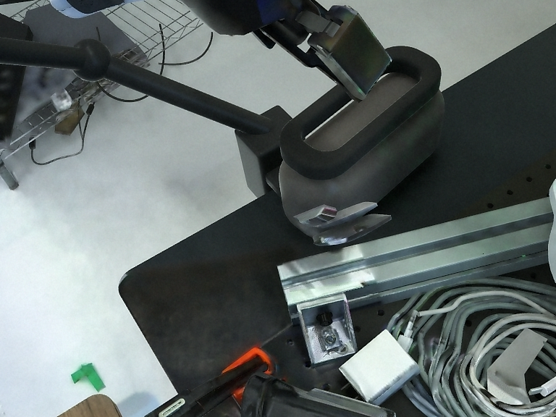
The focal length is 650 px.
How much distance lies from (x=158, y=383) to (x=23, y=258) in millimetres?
493

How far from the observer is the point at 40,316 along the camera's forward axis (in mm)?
1464

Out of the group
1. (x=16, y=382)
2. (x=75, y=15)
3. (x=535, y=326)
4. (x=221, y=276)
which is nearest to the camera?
(x=75, y=15)

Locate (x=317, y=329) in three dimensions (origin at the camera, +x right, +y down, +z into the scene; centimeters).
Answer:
(3.3, 10.0, 53.6)

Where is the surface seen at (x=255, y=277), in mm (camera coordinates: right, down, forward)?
(-20, 64, 596)

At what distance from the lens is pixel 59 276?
4.992 feet

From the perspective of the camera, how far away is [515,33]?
1827 mm

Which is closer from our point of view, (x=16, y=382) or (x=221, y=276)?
(x=221, y=276)

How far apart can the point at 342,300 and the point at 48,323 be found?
1109mm

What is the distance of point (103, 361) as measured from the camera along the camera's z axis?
138.1 cm

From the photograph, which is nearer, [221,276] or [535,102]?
[221,276]

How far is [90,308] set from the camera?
57.56 inches

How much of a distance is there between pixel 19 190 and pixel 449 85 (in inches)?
46.19

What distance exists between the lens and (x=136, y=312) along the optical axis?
0.58 meters

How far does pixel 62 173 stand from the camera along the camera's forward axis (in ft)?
5.61

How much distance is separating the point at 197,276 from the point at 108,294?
3.078ft

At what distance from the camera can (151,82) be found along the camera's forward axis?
593 mm
